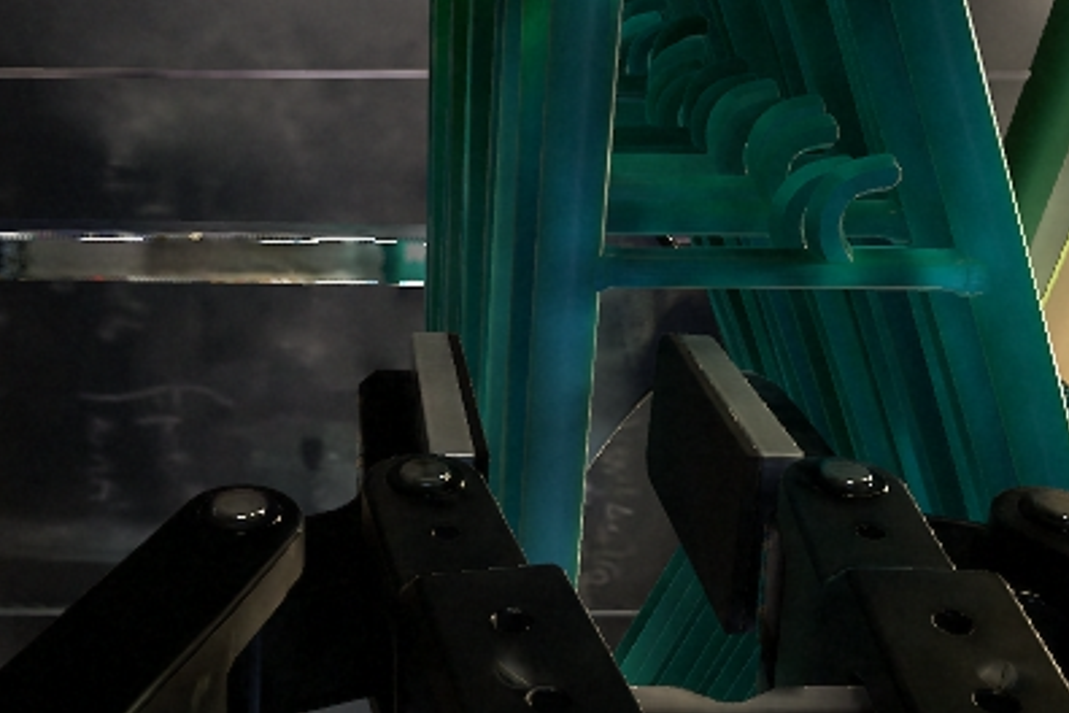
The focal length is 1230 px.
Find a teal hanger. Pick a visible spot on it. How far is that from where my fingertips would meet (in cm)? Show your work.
Where the fingertips would meet: pixel (551, 396), depth ≈ 16.8 cm
Teal hanger: pixel (584, 109), depth ≈ 14.9 cm
Ahead = object depth - fingertip depth = 14.9 - 16.8 = -1.9 cm
Right of the fingertips ≈ 0.1 cm
Down from the fingertips ≈ -3.7 cm
Distance = √(ahead² + right² + down²) = √((-1.9)² + 0.1² + (-3.7)²) = 4.2 cm
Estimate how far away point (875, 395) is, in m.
0.237
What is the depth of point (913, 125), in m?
0.158
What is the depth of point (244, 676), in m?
0.113
